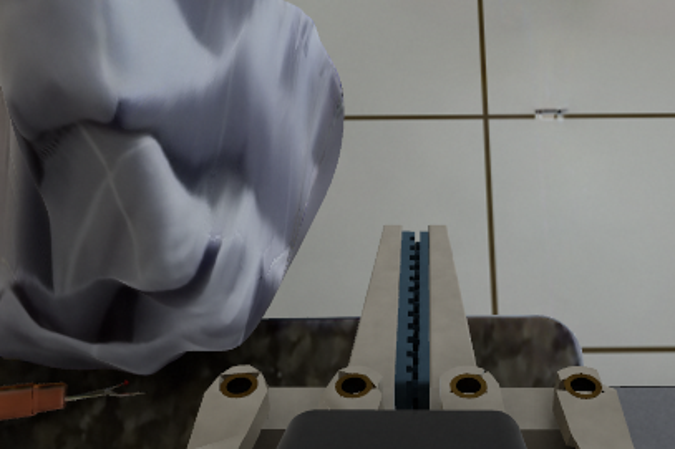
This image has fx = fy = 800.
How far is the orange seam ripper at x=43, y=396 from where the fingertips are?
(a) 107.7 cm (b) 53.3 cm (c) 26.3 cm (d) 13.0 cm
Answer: c
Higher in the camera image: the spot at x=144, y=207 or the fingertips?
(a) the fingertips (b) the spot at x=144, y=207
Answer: b
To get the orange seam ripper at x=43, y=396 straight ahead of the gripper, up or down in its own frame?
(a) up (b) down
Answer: b
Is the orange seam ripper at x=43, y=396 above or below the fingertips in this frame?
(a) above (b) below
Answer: b
